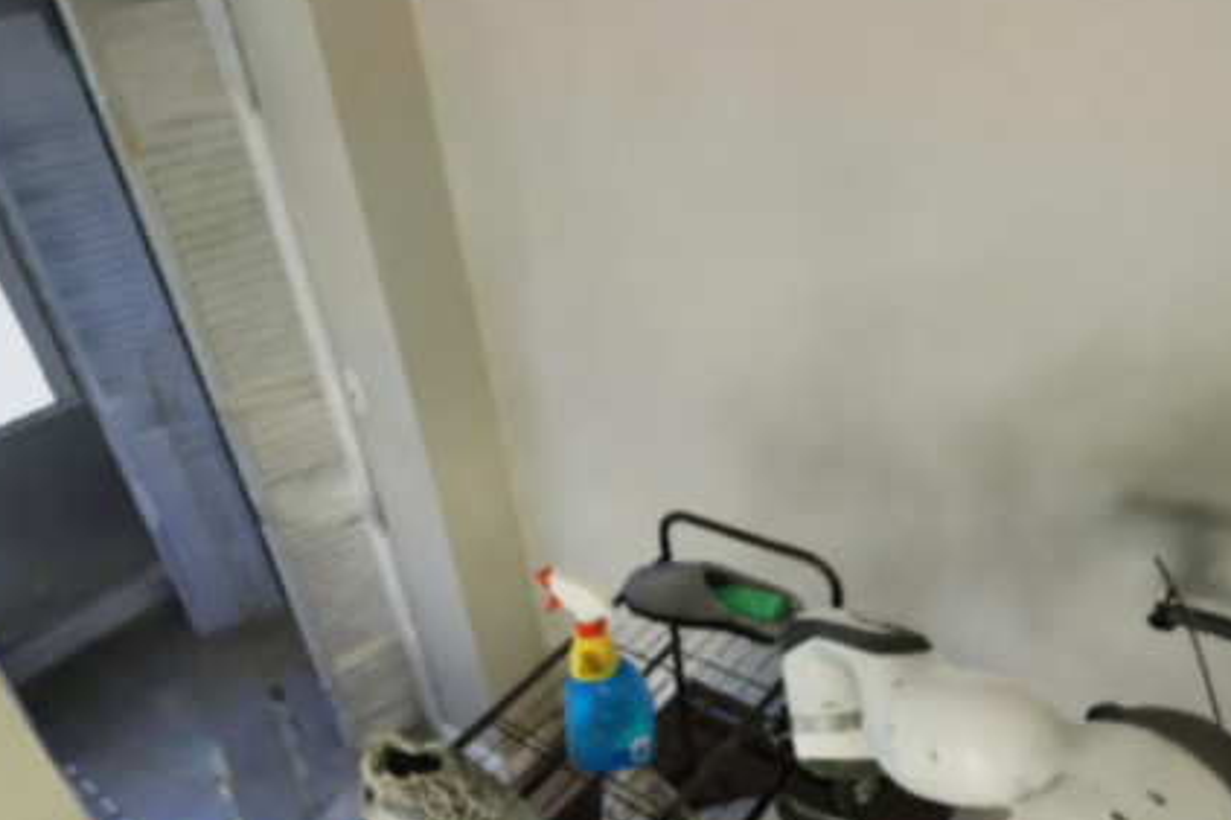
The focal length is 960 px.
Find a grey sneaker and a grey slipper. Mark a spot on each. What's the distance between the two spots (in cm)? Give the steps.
Grey sneaker: pixel (461, 795), depth ~ 104.0 cm
Grey slipper: pixel (656, 585), depth ~ 133.2 cm
Gap across the image ~ 31.6 cm
Depth gap = 133.2 - 104.0 = 29.2 cm
Distance = sqrt(gap across the image**2 + depth gap**2) = sqrt(31.6**2 + 29.2**2) = 43.0 cm
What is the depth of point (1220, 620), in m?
1.163
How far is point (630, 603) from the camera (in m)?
1.369
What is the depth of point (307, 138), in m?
1.769
